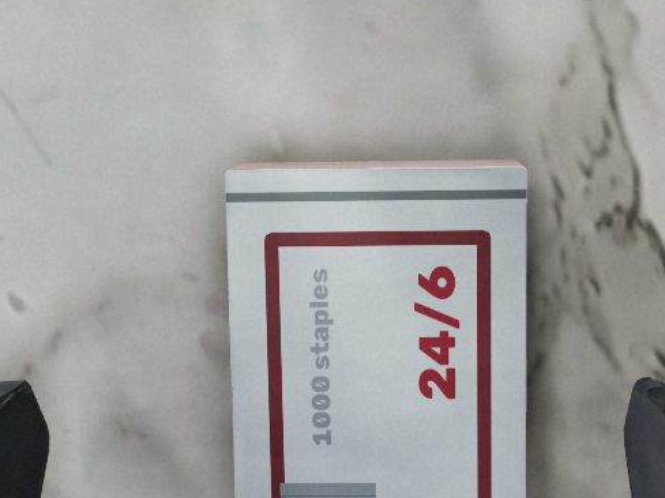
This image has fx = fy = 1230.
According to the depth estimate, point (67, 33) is 6.4 inches from the camera.
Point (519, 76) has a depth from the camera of 6.3 inches.
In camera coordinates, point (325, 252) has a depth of 5.9 inches.
